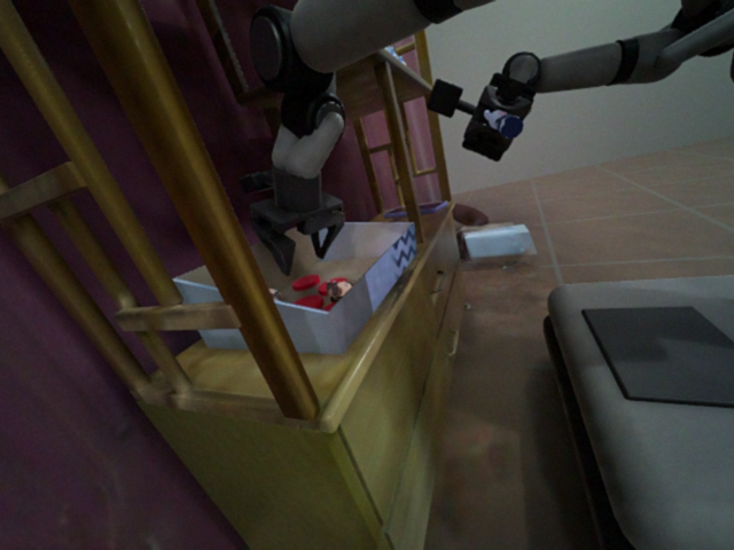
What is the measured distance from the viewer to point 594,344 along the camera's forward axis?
1.328ft

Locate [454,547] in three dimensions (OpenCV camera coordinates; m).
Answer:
(0.128, 0.389, 0.393)

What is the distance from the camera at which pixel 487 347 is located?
29.13 inches

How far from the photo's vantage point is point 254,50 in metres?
0.269

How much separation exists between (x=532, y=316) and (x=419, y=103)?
1.282 m

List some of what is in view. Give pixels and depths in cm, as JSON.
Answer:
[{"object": "figurine", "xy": [498, 123], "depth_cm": 31.9}, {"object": "white box", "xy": [478, 248], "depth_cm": 123.5}]

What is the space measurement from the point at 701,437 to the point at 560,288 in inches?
13.59

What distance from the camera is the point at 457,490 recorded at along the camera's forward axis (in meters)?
0.455

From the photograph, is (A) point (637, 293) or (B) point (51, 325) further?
(A) point (637, 293)

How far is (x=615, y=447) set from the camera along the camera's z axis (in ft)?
0.937

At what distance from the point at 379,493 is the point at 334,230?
12.09 inches

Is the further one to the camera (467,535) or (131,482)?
(467,535)

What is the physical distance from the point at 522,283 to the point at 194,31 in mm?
1081

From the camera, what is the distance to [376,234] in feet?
1.586

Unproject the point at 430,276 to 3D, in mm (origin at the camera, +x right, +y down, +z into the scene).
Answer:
(122, 3, 517)

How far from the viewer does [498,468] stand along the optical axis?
467 mm

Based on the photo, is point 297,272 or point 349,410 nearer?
point 349,410

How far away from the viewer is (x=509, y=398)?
0.582m
